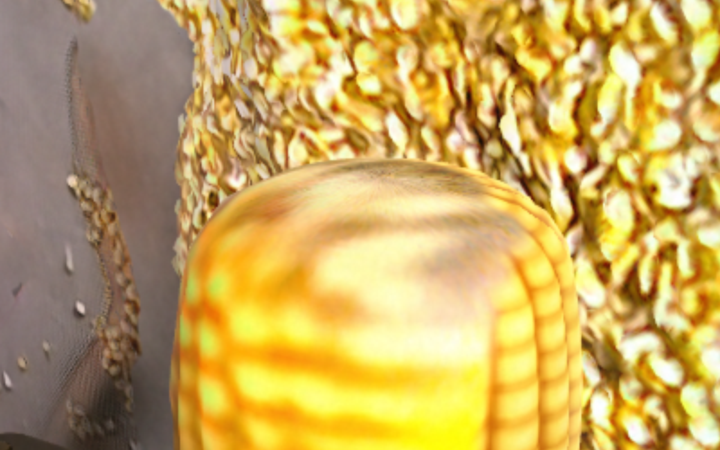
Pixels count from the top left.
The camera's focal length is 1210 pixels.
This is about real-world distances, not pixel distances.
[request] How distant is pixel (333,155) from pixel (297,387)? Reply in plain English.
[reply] Straight line: 28 centimeters.
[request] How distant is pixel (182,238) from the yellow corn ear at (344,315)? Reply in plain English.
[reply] Straight line: 41 centimeters.
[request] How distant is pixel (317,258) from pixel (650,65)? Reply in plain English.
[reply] Straight line: 19 centimeters.
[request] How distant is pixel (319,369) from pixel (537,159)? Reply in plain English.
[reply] Straight line: 22 centimeters.
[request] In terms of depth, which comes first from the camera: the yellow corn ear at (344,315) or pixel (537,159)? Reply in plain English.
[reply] The yellow corn ear at (344,315), I think.
